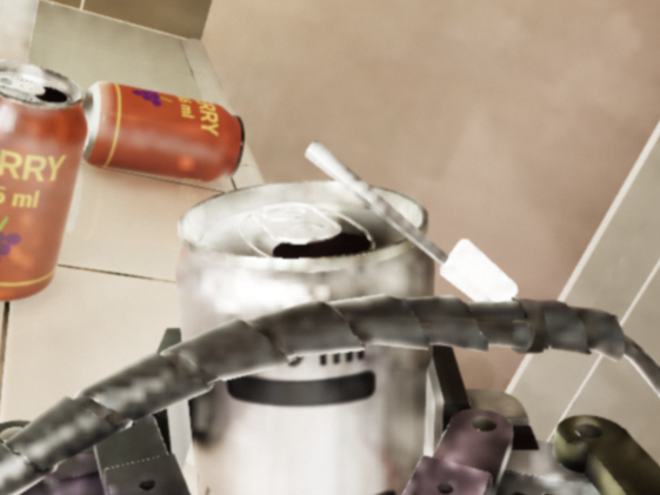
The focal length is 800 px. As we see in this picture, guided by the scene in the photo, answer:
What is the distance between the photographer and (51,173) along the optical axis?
41.6 centimetres

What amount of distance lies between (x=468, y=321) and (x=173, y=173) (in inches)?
20.93

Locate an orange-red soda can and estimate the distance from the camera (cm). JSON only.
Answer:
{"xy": [205, 133], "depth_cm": 63.5}

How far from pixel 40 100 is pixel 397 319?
1.084ft

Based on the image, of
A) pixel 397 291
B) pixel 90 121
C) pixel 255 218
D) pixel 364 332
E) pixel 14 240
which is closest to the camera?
pixel 364 332

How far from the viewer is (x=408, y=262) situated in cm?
16.1

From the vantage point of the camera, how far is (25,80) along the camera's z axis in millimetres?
428

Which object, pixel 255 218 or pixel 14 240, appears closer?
pixel 255 218

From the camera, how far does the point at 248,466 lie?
0.545 ft

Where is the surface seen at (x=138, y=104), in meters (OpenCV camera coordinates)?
(-0.146, -0.109, 0.612)

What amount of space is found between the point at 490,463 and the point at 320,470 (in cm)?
3.9

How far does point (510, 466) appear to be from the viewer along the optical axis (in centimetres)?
14.8

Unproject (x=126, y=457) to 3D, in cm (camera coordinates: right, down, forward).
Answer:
(-3.6, 3.8, 14.2)

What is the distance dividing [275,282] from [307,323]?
0.022 meters

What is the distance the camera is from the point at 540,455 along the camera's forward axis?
0.497 feet

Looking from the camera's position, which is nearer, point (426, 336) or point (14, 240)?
point (426, 336)

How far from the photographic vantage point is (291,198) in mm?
198

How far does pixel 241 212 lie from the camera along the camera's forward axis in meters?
0.193
